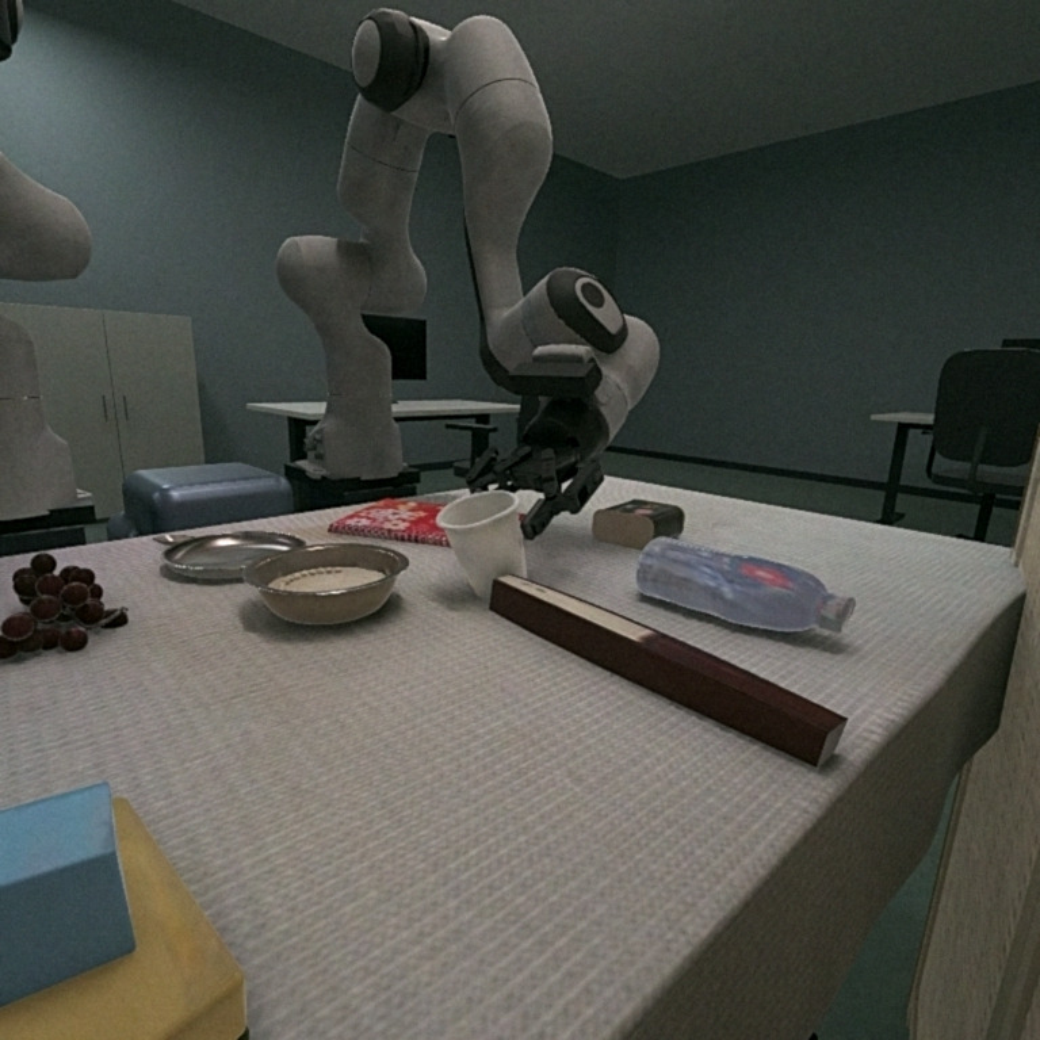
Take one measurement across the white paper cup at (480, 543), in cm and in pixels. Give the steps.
True span: about 6.5 cm
Opposite edges: (457, 557), (519, 522)
Apparent span = sqrt((519 - 457)^2 + (557 - 522)^2) = 71 px
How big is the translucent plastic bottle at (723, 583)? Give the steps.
True span: about 15.6 cm
Opposite edges: (637, 562), (820, 608)
Apparent span = sqrt((820 - 637)^2 + (608 - 562)^2) = 189 px
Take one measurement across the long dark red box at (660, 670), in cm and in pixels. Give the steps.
True span: about 4.1 cm
Opposite edges: (651, 691), (676, 638)
Apparent span = sqrt((676 - 651)^2 + (691 - 638)^2) = 59 px
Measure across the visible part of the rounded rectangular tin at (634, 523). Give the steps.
True span: about 12.1 cm
Opposite edges: (593, 516), (682, 531)
Apparent span = sqrt((682 - 593)^2 + (531 - 516)^2) = 90 px
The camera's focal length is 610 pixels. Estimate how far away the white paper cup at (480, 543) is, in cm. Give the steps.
Depth = focal length * true span / apparent span = 610 * 6.5 / 71 = 55.8 cm
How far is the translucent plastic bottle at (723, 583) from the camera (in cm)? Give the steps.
Depth = focal length * true span / apparent span = 610 * 15.6 / 189 = 50.3 cm
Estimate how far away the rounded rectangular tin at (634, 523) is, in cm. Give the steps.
Depth = focal length * true span / apparent span = 610 * 12.1 / 90 = 82.0 cm
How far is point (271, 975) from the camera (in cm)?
21.2
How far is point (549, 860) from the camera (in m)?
0.266
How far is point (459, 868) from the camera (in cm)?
26.0
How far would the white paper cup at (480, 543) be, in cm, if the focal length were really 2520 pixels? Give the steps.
Depth = focal length * true span / apparent span = 2520 * 6.5 / 71 = 230.7 cm
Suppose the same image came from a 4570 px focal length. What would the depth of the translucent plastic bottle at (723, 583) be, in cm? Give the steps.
Depth = focal length * true span / apparent span = 4570 * 15.6 / 189 = 377.2 cm
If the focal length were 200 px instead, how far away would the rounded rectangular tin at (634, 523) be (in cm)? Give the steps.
Depth = focal length * true span / apparent span = 200 * 12.1 / 90 = 26.9 cm
